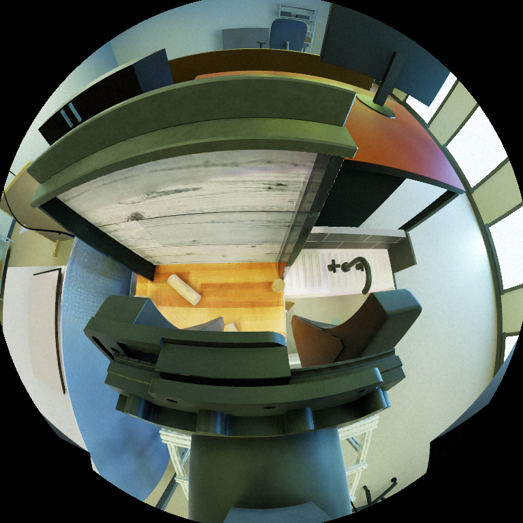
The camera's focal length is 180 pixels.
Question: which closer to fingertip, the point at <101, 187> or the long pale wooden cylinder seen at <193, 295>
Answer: The point at <101, 187> is the nearer one.

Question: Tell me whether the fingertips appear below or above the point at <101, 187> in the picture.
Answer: In the picture, the fingertips are below the point at <101, 187>.

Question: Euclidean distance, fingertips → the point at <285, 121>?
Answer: I estimate 160 mm.

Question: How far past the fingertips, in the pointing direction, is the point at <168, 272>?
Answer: Roughly 256 mm ahead of the tips.

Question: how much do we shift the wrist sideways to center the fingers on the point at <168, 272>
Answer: Roughly 226 mm to the left for the point at <168, 272>.

